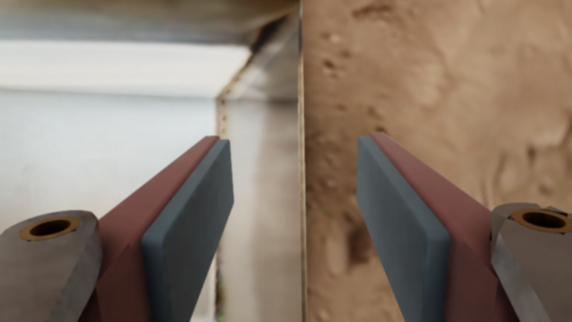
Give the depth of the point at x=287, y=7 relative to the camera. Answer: 10.6 cm
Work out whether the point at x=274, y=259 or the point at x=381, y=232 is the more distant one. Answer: The point at x=274, y=259
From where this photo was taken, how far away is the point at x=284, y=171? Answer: 16.0 cm
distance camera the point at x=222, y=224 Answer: 9.6 cm
